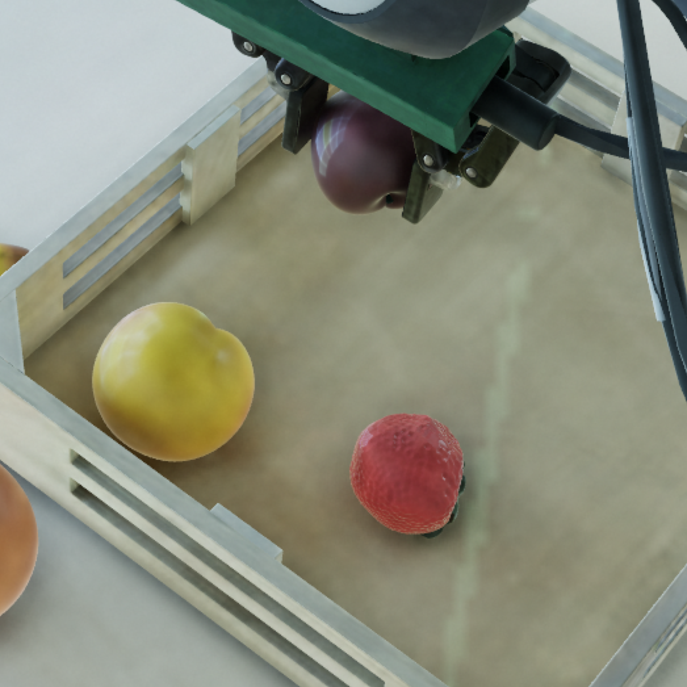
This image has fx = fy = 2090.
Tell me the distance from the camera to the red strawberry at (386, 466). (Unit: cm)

About 78.0 cm

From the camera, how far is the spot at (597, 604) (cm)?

About 80.0 cm

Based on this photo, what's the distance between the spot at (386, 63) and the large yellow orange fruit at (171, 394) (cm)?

About 18.7 cm

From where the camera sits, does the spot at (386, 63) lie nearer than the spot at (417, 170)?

Yep

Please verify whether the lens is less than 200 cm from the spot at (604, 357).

Yep

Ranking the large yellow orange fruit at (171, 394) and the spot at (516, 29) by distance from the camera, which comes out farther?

The spot at (516, 29)

